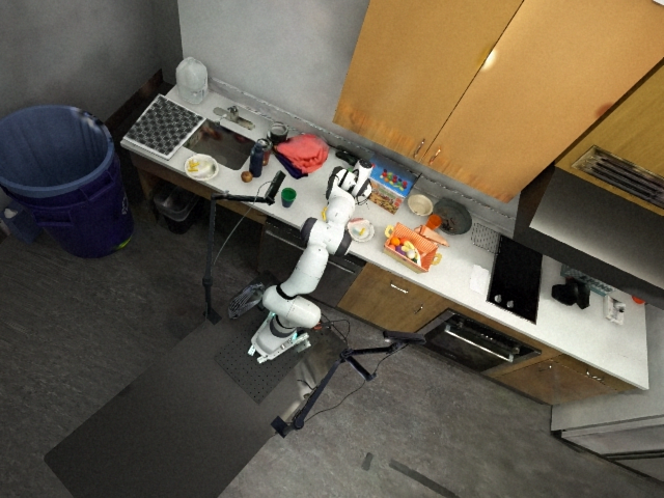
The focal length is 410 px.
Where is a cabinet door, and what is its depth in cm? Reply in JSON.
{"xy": [416, 59], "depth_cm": 152.2}
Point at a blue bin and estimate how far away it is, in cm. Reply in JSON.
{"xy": [38, 157], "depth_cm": 240.0}
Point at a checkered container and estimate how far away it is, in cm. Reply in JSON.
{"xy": [402, 231], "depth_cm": 225.2}
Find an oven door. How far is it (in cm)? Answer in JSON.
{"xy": [486, 364], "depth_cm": 267.6}
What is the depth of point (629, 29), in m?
1.213
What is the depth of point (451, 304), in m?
2.292
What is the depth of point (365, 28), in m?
1.499
